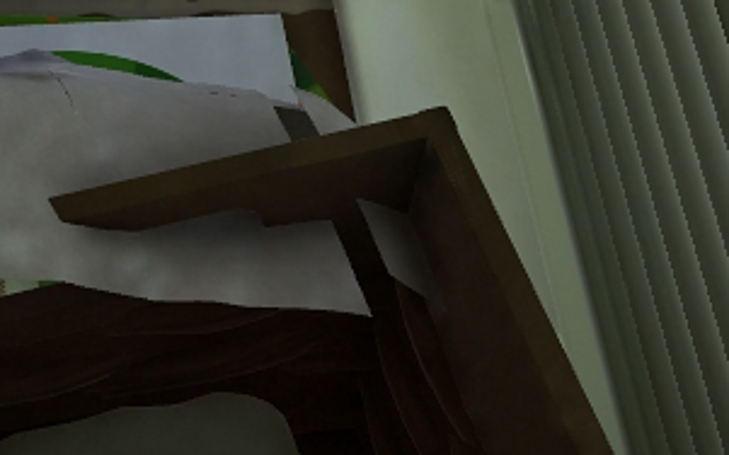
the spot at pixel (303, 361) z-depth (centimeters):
62.9
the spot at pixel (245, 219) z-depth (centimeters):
57.8
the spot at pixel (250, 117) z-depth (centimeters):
60.1
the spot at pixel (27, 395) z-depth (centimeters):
59.0
